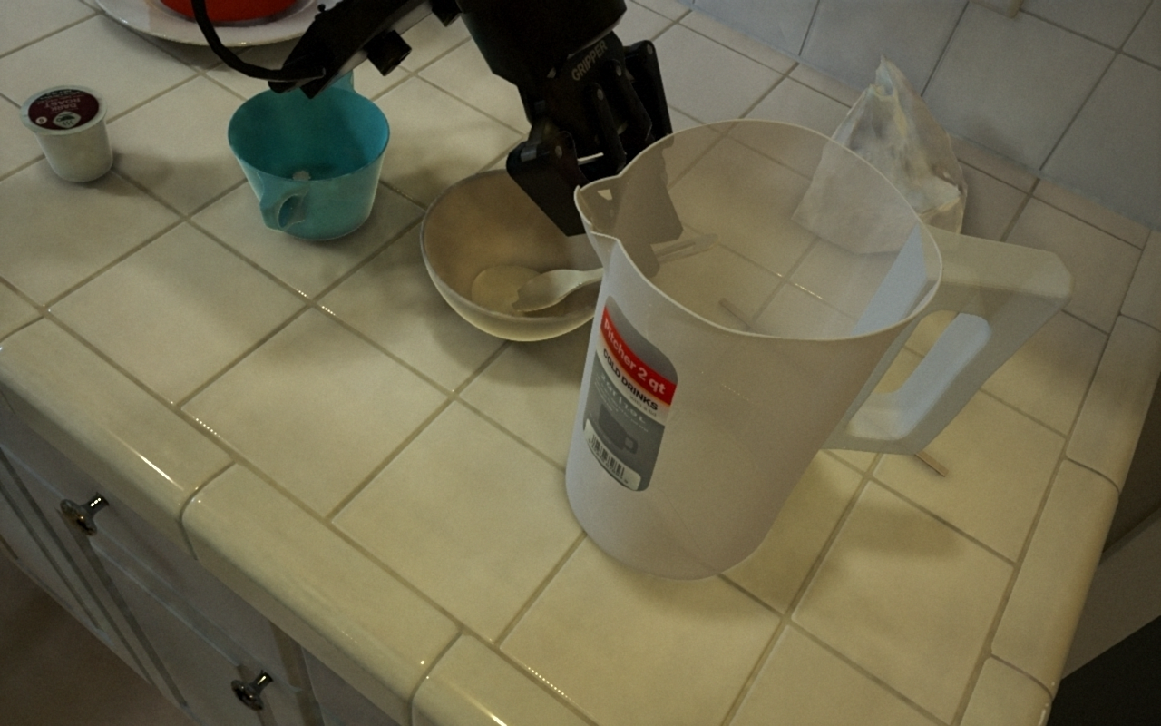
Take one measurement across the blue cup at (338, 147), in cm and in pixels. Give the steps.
Real size: about 9.4 cm
Edge pixels: (251, 186), (388, 125)
Apparent size = sqrt((388 - 251)^2 + (186 - 125)^2) = 150 px
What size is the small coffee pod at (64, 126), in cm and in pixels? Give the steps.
Real size: about 6.0 cm
Edge pixels: (61, 85), (70, 180)
Apparent size = sqrt((70 - 61)^2 + (180 - 85)^2) = 95 px
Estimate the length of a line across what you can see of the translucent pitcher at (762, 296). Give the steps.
Real size: about 17.7 cm
Edge pixels: (665, 137), (857, 450)
Apparent size = sqrt((857 - 665)^2 + (450 - 137)^2) = 367 px
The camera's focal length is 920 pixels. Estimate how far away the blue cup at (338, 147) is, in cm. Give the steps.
Depth = focal length * real size / apparent size = 920 * 9.4 / 150 = 57.7 cm
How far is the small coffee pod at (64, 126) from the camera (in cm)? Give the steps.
Depth = focal length * real size / apparent size = 920 * 6.0 / 95 = 58.1 cm
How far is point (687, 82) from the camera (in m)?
0.771
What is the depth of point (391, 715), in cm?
47.6
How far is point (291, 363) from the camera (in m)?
0.541
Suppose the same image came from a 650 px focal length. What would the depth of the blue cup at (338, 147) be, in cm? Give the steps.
Depth = focal length * real size / apparent size = 650 * 9.4 / 150 = 40.7 cm
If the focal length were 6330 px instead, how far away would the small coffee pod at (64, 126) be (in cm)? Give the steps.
Depth = focal length * real size / apparent size = 6330 * 6.0 / 95 = 399.8 cm
